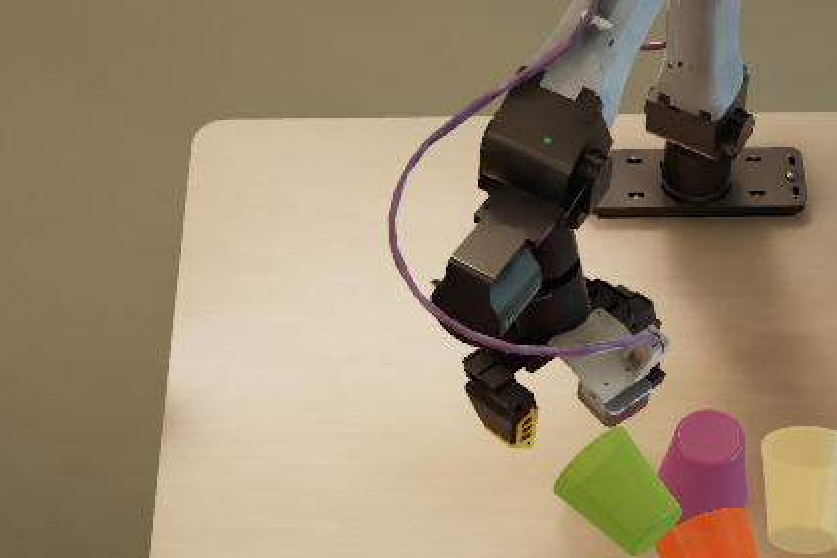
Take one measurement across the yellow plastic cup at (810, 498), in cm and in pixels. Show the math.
Physical size ≈ 10.3 cm
Opposite edges: (810, 426), (810, 554)
Size in pixels = 554 - 426 = 128 px
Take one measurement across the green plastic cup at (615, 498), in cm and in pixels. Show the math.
Physical size ≈ 6.6 cm
Opposite edges: (590, 522), (651, 466)
Size in pixels = √((651 - 590)² + (522 - 466)²) = 83 px
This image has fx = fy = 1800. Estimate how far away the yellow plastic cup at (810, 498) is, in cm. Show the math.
Depth = focal length × physical size / size in pixels = 1800 × 10.3 / 128 = 144.8 cm
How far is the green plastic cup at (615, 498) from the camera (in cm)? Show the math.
Depth = focal length × physical size / size in pixels = 1800 × 6.6 / 83 = 143.1 cm
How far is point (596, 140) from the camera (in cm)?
122.9
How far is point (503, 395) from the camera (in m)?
1.34
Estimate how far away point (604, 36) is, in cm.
122.0
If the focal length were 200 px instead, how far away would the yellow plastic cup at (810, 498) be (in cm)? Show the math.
Depth = focal length × physical size / size in pixels = 200 × 10.3 / 128 = 16.1 cm
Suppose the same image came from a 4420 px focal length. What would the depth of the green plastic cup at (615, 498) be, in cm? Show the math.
Depth = focal length × physical size / size in pixels = 4420 × 6.6 / 83 = 351.5 cm
